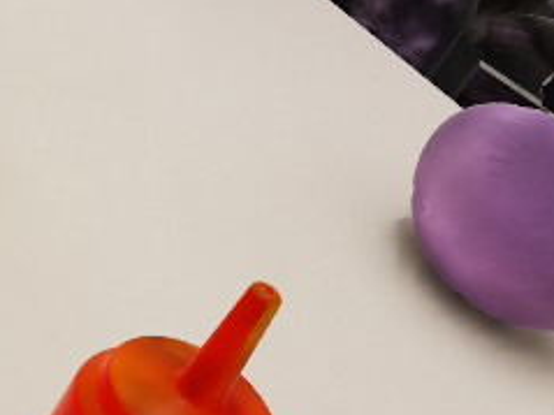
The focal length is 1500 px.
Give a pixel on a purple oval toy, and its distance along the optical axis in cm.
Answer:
[508,170], 48.2 cm

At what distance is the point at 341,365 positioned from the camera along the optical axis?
44.0cm

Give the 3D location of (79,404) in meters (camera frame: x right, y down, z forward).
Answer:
(-0.028, 0.029, 0.215)

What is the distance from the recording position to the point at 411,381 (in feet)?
1.490

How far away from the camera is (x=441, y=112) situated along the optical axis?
0.638 m

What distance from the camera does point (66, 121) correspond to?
0.465 m

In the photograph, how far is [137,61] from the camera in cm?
52.5

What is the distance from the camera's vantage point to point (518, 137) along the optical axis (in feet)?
1.599

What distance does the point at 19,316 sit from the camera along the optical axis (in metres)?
0.375

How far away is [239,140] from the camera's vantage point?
1.703ft
